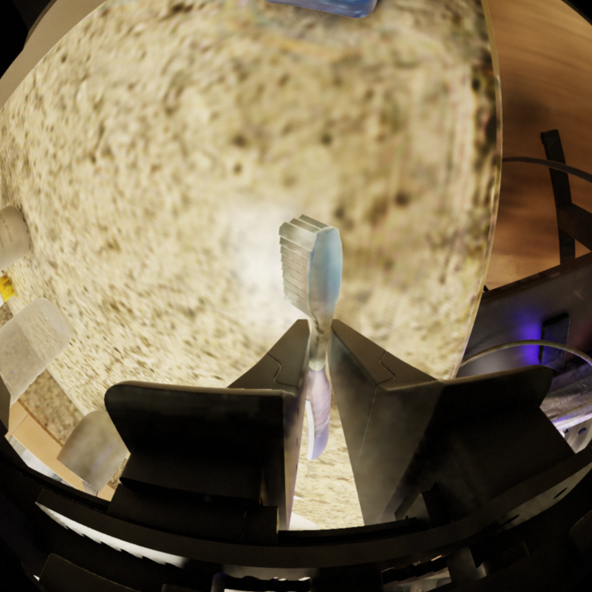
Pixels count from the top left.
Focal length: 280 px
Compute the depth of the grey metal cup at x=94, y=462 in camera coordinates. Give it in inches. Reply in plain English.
The z-distance from the camera to the grey metal cup at x=94, y=462 is 10.2 inches.

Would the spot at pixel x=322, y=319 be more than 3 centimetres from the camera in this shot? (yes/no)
yes

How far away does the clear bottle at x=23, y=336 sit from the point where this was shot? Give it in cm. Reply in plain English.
The z-distance from the camera to the clear bottle at x=23, y=336 is 16.7 centimetres.

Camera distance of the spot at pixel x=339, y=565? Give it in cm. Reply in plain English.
The z-distance from the camera to the spot at pixel x=339, y=565 is 2.2 centimetres.

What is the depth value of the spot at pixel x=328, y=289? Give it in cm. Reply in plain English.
The camera sees the spot at pixel x=328, y=289 at a depth of 7.7 centimetres.

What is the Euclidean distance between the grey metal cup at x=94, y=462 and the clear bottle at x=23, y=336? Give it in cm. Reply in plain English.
Straight-line distance, the grey metal cup at x=94, y=462 to the clear bottle at x=23, y=336: 20.6 centimetres.

